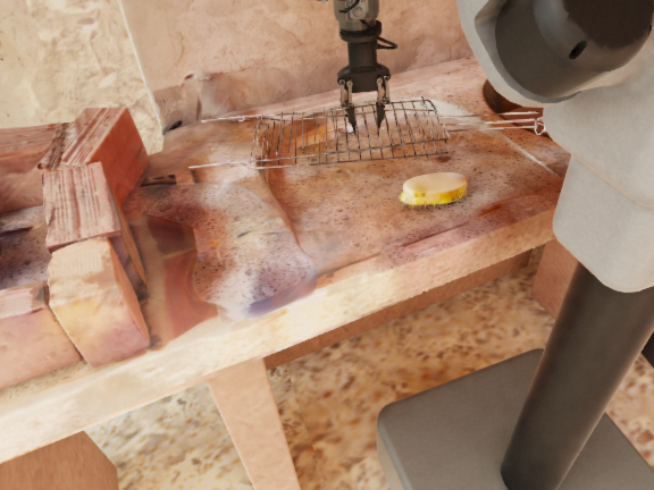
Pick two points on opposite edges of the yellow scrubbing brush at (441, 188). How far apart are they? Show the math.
Physical size ≈ 11.2 cm
Endpoints: (400, 194), (466, 186)
Size in pixels = sqrt((466 - 400)^2 + (194 - 186)^2) = 66 px
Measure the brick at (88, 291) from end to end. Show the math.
Physical size ≈ 15.5 cm
Endpoints: (67, 246), (119, 358)
Size in pixels = sqrt((119 - 67)^2 + (358 - 246)^2) = 123 px
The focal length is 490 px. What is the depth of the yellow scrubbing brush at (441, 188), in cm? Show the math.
Distance = focal length * physical size / size in pixels = 490 * 11.2 / 66 = 83.2 cm
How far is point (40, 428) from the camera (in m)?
0.61
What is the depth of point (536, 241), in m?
0.84
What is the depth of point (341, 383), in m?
1.65
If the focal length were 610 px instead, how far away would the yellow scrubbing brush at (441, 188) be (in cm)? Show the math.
Distance = focal length * physical size / size in pixels = 610 * 11.2 / 66 = 103.5 cm
